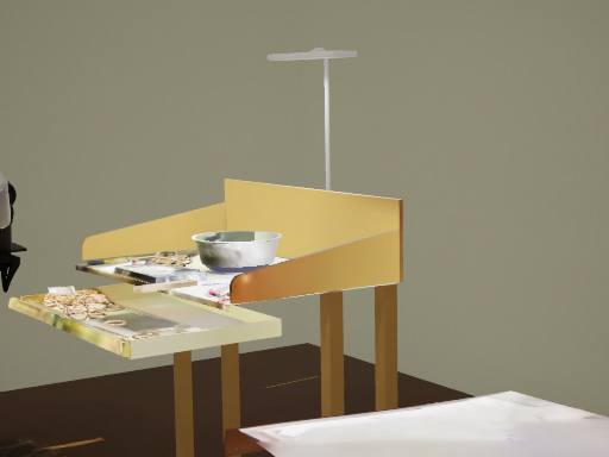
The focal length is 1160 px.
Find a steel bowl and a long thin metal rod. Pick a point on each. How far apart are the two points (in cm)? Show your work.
Steel bowl: at (257, 255), depth ≈ 297.9 cm
Long thin metal rod: at (121, 260), depth ≈ 318.8 cm
Difference in the image plane ≈ 38.0 cm
Depth difference = 318.8 - 297.9 = 20.9 cm
Distance = sqrt(difference in the image plane^2 + depth difference^2) = sqrt(38.0^2 + 20.9^2) = 43.4 cm
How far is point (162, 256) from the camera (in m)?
3.14
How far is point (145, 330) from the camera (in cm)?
276.7
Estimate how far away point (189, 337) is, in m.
2.56
